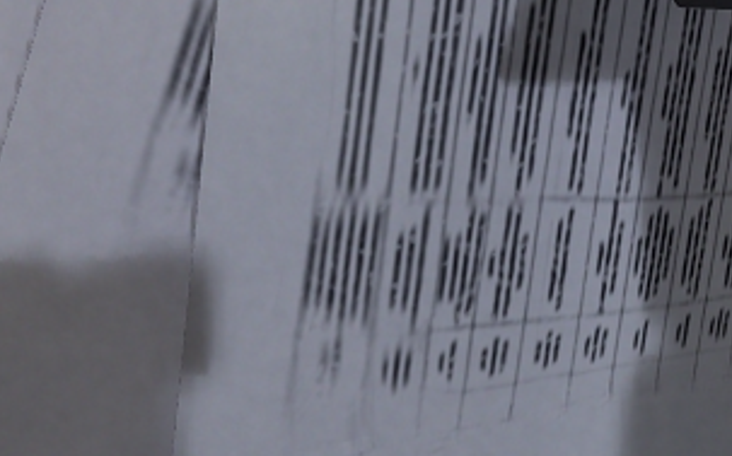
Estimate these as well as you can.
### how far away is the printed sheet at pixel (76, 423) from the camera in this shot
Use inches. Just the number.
7.4

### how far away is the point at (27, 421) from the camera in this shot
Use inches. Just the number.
7.2

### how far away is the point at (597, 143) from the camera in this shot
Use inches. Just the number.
10.3

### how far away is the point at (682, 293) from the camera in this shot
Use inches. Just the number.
11.7

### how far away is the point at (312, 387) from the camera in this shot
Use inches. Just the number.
8.6

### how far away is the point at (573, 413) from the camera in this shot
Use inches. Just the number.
10.9

